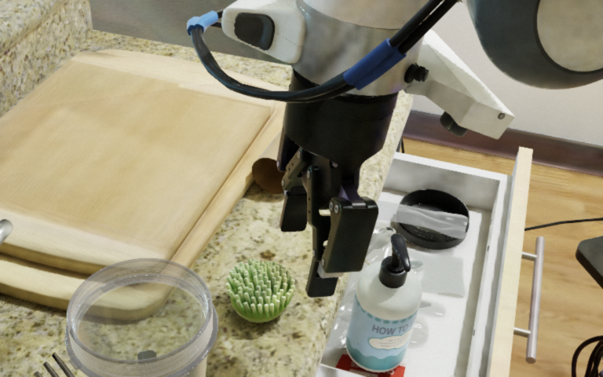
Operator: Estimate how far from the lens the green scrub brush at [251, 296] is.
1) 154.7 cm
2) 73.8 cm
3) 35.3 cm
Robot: 2
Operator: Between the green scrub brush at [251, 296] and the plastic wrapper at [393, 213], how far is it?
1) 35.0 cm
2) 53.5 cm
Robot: 1
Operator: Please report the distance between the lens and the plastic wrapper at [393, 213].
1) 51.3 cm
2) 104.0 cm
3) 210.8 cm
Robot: 2
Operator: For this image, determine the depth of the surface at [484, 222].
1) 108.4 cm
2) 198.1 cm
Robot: 1
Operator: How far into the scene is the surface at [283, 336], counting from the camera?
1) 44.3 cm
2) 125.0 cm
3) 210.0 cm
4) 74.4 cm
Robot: 4
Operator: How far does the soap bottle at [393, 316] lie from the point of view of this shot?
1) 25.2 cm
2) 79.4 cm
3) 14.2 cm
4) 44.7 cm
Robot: 2
